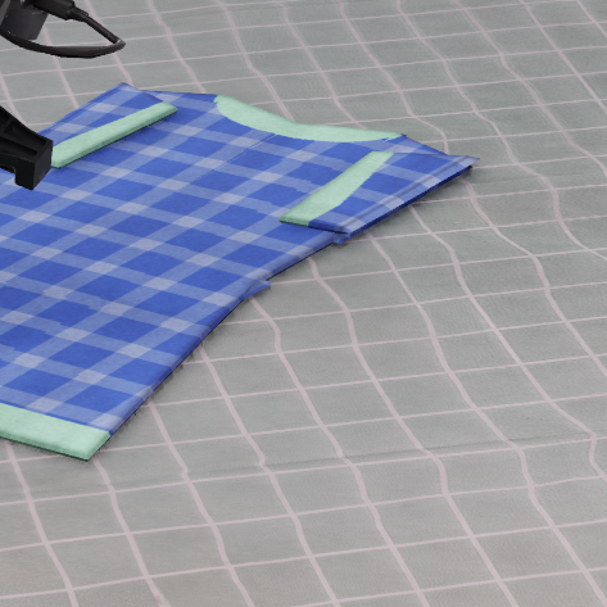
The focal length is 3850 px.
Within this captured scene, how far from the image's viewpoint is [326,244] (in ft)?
7.055

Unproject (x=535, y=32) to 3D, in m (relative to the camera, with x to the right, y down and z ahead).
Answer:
(0.150, -0.175, 2.488)

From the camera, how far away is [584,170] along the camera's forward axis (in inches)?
88.96

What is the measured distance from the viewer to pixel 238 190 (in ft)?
7.297

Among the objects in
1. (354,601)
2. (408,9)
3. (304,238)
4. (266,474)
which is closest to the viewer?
(354,601)

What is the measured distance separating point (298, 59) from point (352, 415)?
543mm

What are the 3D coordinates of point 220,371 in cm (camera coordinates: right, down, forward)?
(-4.3, 3.5, 200.1)

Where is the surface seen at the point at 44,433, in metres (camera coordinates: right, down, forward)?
(-0.129, 0.065, 1.922)

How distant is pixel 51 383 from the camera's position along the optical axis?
1.978m

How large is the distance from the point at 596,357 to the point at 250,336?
0.183 m

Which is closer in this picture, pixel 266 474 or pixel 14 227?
pixel 266 474

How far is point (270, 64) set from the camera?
2439 mm

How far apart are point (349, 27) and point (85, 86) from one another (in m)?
0.197

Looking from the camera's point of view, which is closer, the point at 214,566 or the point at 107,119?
the point at 214,566

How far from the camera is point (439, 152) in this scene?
2276 millimetres

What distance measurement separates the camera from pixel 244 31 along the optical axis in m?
2.500

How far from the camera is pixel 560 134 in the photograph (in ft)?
7.597

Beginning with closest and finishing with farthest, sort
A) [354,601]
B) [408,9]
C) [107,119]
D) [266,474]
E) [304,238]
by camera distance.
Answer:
[354,601], [266,474], [304,238], [107,119], [408,9]

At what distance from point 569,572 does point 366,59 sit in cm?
72.3

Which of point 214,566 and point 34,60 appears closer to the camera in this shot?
point 214,566

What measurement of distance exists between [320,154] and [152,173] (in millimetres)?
102

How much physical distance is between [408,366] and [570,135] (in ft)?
1.162

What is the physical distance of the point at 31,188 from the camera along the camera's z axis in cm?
188.4
